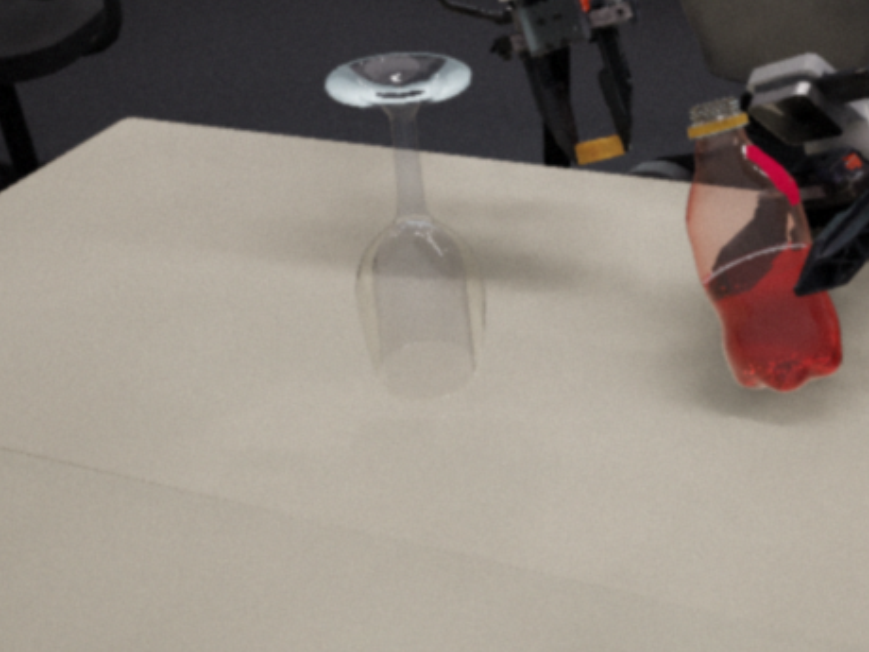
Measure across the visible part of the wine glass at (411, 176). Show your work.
Actual size ≈ 18.4 cm
Endpoints: (394, 53), (443, 398)
Size in pixels = √((443 − 394)² + (398 − 53)²) = 348 px
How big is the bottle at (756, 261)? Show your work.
Actual size ≈ 15.5 cm
Endpoints: (707, 102), (797, 389)
Size in pixels = √((797 − 707)² + (389 − 102)²) = 301 px
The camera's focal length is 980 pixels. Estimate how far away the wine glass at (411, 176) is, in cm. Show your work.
Distance = focal length × actual size / size in pixels = 980 × 18.4 / 348 = 51.8 cm
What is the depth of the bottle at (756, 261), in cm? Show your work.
Distance = focal length × actual size / size in pixels = 980 × 15.5 / 301 = 50.5 cm
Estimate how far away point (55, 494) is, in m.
0.479
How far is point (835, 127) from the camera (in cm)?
53.8
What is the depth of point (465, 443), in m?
0.506
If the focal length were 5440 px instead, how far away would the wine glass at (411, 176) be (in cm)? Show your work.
Distance = focal length × actual size / size in pixels = 5440 × 18.4 / 348 = 287.6 cm
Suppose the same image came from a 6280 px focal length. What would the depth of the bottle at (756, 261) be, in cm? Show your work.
Distance = focal length × actual size / size in pixels = 6280 × 15.5 / 301 = 323.4 cm
